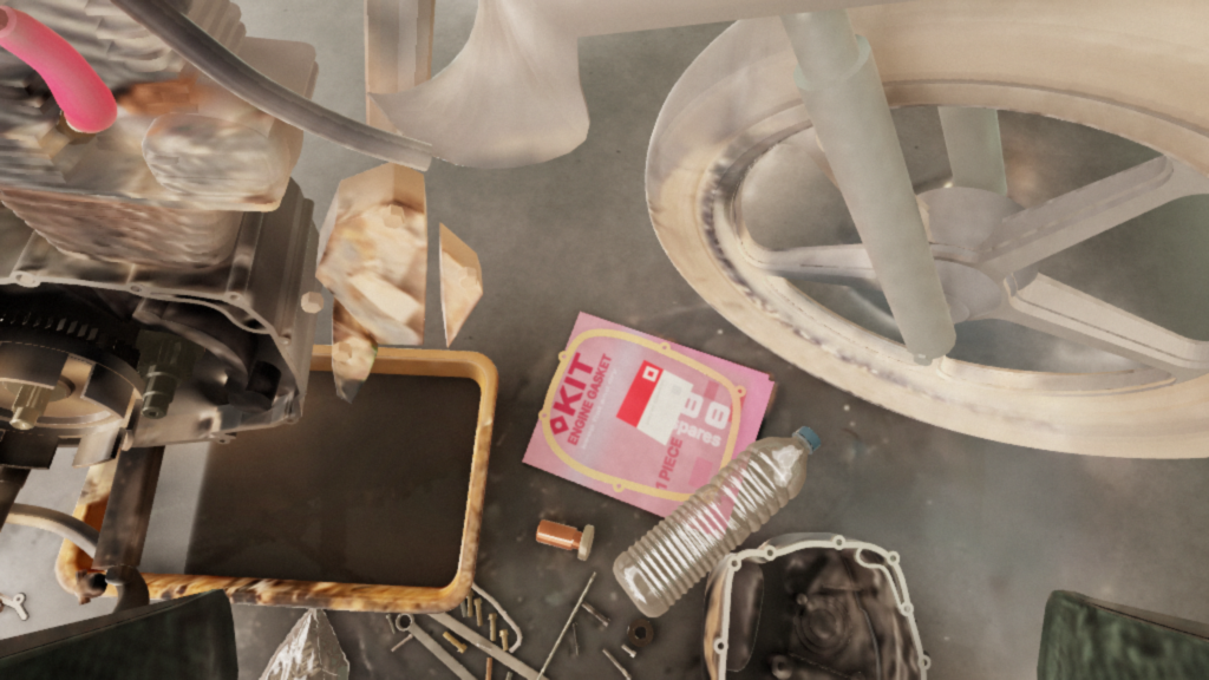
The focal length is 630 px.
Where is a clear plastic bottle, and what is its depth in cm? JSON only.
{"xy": [644, 574], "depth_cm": 67.1}
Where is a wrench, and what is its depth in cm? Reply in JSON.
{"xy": [430, 642], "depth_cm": 71.2}
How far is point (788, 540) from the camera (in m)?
0.694
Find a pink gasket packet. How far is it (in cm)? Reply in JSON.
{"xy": [649, 398], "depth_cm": 80.4}
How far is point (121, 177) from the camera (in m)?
0.321
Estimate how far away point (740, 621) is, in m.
0.658
